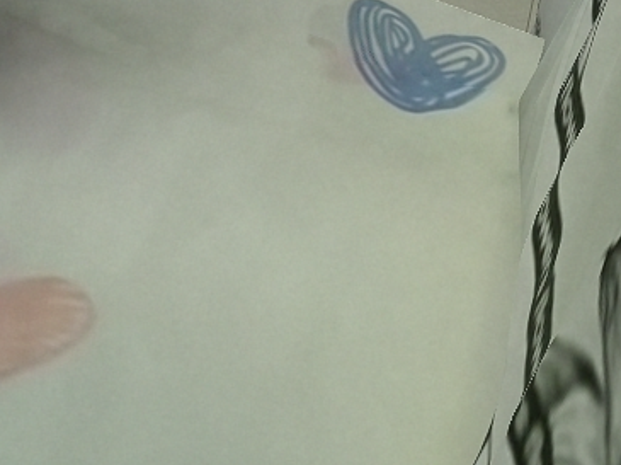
How far back from the lens is point x=541, y=96?
Answer:
63.1 centimeters from the camera.
For this image, determine the depth of point x=82, y=324.
Answer:
Somewhere near 52.4 centimeters.
Is the camera more than 40 centimeters away from point x=609, y=4? Yes or no?
Answer:
yes
Tell me whether point x=467, y=322 is closer to the camera than point x=370, y=74. Yes or no?
Answer:
yes
